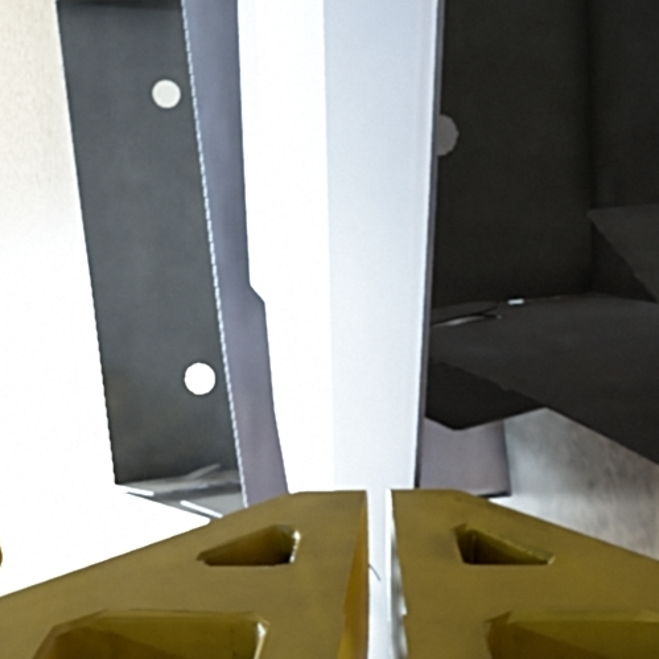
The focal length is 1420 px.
The spot at pixel [538, 180] is farther from the camera than the spot at pixel [616, 219] by 13 centimetres.
The spot at pixel [329, 371] is farther from the camera than the spot at pixel [305, 601] by 4 centimetres.
The spot at pixel [123, 98] is farther from the camera than the spot at pixel [414, 637] by 50 centimetres.
Along the camera's viewing axis, the spot at pixel [370, 74] is 10 centimetres out.
